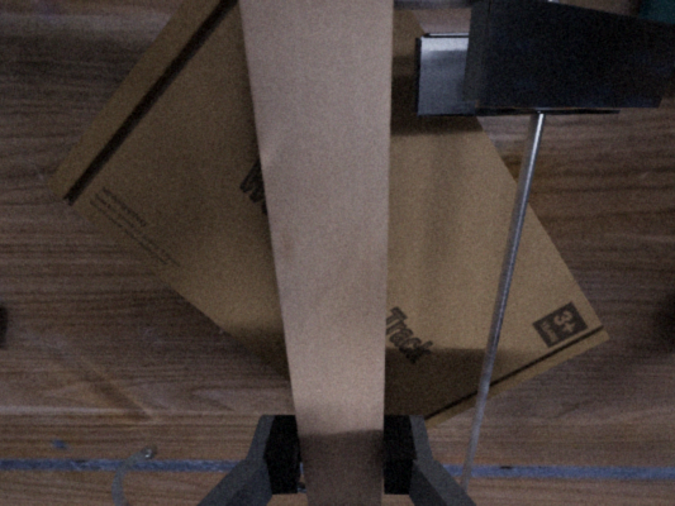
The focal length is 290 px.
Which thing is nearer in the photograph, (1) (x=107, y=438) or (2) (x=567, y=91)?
(2) (x=567, y=91)

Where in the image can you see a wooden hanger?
(561, 62)

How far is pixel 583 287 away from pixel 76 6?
33.3 cm

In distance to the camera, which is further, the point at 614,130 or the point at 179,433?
the point at 179,433

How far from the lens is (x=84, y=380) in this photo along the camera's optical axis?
0.26 metres

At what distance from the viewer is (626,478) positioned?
0.27 meters

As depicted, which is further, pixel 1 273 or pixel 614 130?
pixel 1 273

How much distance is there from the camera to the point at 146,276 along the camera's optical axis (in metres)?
0.21

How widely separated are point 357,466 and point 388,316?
0.192 feet

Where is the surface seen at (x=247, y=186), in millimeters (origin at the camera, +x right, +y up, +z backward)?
(-34, 26, -116)

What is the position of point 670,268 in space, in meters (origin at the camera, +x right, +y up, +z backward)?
(0.224, -0.011, -0.182)

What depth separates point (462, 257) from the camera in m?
0.12

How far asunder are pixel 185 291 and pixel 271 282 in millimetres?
40

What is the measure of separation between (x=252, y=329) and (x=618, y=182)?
0.732 feet

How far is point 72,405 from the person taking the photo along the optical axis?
0.28 meters

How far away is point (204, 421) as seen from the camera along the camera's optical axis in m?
0.27

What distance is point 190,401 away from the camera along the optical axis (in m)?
0.26

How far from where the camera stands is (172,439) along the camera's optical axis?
28.7 cm
